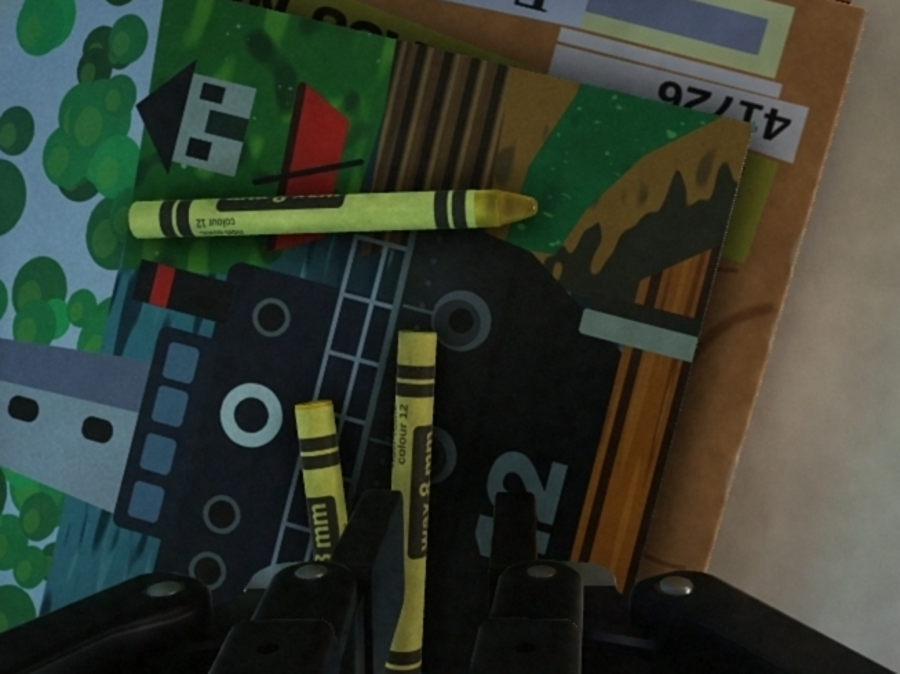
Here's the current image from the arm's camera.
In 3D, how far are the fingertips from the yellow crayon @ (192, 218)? 9.1 centimeters
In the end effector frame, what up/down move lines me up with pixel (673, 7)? up by 10.4 centimeters
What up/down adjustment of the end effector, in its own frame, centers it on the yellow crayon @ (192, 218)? up by 5.8 centimeters
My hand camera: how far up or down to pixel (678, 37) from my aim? up by 9.7 centimeters
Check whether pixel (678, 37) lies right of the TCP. yes
